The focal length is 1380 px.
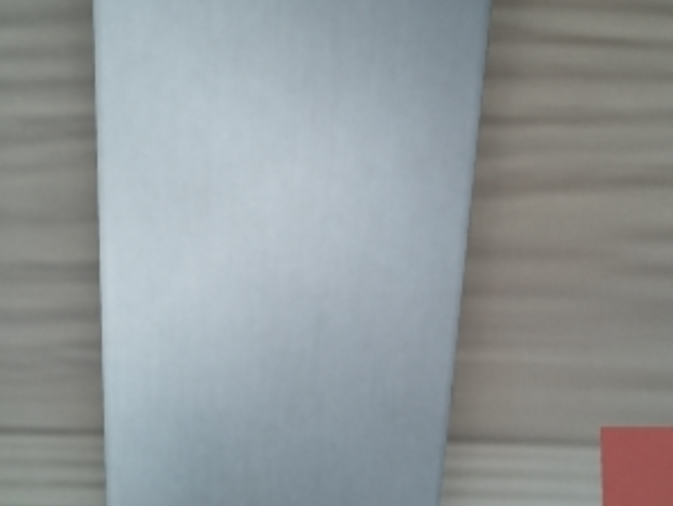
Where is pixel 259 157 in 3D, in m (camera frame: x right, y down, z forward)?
(-0.009, -0.011, 0.160)

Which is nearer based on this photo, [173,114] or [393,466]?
[173,114]

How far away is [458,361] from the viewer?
174mm

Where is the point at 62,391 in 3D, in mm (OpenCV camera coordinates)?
(-35, 18, 177)

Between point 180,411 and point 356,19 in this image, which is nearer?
point 356,19

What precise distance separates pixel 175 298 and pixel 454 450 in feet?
0.137

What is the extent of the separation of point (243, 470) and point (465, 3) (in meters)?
0.067

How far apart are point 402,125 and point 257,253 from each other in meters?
0.024

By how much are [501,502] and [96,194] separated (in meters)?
0.067

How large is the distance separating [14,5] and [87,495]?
0.066 meters

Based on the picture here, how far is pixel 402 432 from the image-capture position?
17.6 cm

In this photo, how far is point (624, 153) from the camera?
16.2 cm

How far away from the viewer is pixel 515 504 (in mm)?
183

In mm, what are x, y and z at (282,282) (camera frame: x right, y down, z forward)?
(-7, 4, 167)

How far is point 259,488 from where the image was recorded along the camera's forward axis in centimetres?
18.0

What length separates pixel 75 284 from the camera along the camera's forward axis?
0.560 ft

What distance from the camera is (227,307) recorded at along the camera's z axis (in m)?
0.168

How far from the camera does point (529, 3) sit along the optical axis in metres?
0.155

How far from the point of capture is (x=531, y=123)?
0.161 meters
